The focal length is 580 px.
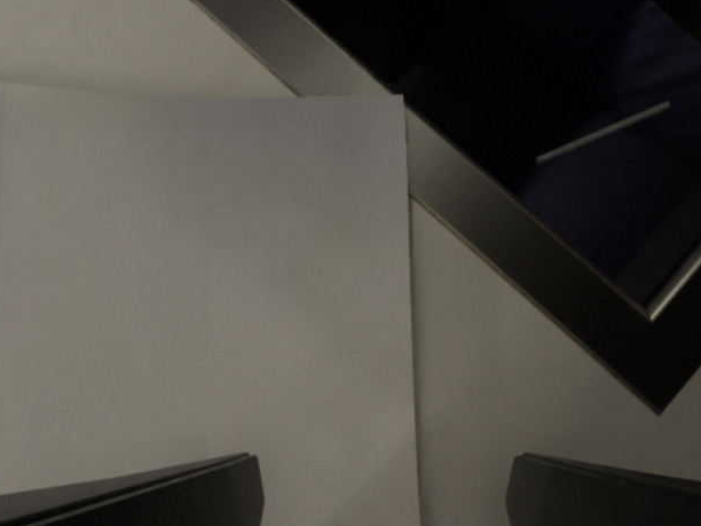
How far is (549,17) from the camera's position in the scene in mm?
556

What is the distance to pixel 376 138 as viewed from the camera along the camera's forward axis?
153 mm

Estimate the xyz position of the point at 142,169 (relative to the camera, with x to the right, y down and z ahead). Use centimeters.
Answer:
(-5.1, -2.1, 15.0)

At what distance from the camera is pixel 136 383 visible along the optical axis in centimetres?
13.4

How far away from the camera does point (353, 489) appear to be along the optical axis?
0.418ft

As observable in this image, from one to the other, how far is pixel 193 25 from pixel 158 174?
1.70 inches

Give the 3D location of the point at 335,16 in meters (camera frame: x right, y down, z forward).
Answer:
(-0.005, -0.094, 0.249)

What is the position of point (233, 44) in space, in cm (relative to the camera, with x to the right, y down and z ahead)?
(-3.0, -5.5, 16.4)

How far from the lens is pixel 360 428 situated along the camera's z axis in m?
0.132

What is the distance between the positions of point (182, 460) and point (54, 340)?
0.042 meters

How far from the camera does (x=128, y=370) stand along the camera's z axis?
135mm

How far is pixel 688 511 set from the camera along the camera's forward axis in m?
0.041

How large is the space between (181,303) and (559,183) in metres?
0.462

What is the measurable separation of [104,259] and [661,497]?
13.2 cm

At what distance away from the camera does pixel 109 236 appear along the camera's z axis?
0.477 feet

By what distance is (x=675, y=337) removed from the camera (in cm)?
13.9
